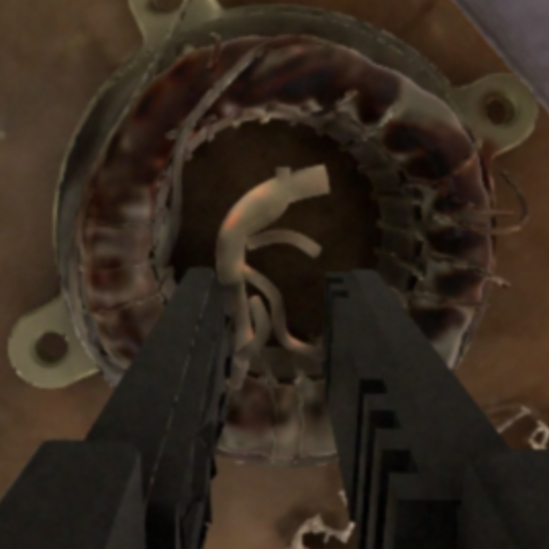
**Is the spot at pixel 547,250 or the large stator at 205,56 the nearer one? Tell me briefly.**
It looks like the large stator at 205,56 is nearer.

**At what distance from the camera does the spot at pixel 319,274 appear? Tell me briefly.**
131 mm from the camera.

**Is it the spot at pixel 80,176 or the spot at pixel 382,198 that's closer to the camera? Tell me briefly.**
The spot at pixel 80,176, it seems.

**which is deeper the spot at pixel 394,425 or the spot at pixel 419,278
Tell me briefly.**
The spot at pixel 419,278, by depth.

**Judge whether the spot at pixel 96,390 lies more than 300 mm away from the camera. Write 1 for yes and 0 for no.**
0

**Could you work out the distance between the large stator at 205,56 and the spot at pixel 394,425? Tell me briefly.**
It comes to 64 mm.

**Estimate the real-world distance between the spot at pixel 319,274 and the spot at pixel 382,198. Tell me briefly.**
My estimate is 34 mm.

